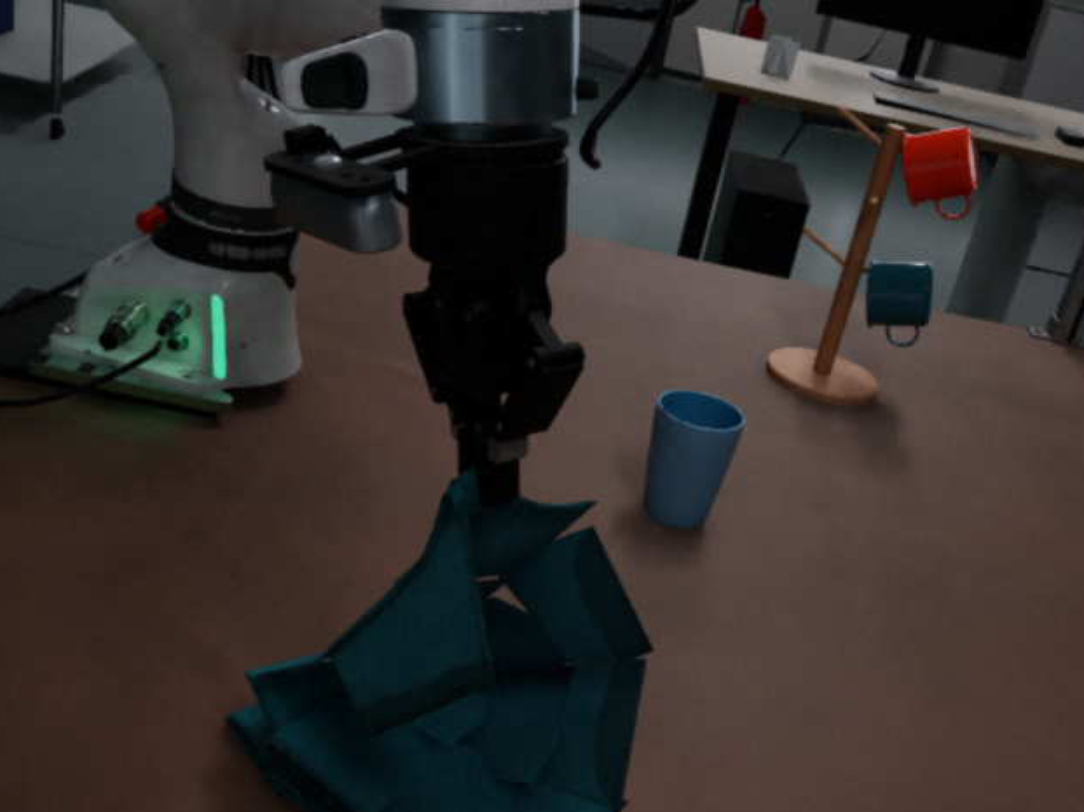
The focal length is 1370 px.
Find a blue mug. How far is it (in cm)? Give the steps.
Location: (903, 290)
Opposite edges: (865, 301), (929, 305)
Size in the image = sqrt((929 - 865)^2 + (305 - 301)^2) = 64 px
Physical size: about 6.9 cm
Distance from the camera = focal length * physical size / size in the image = 1370 * 6.9 / 64 = 147.7 cm
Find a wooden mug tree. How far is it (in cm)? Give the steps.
Location: (793, 376)
Opposite edges: (815, 401), (892, 124)
Size in the image = sqrt((892 - 815)^2 + (401 - 124)^2) = 288 px
Physical size: about 30.8 cm
Distance from the camera = focal length * physical size / size in the image = 1370 * 30.8 / 288 = 146.5 cm
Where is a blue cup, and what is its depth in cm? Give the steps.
Location: (678, 460)
Opposite edges: (672, 527), (705, 392)
Size in the image = sqrt((705 - 672)^2 + (527 - 392)^2) = 139 px
Physical size: about 12.5 cm
Distance from the camera = focal length * physical size / size in the image = 1370 * 12.5 / 139 = 123.2 cm
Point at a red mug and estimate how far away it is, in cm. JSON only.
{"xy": [933, 163], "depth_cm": 143.5}
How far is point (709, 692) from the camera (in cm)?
100.7
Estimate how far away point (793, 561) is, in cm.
120.9
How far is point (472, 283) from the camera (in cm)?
65.0
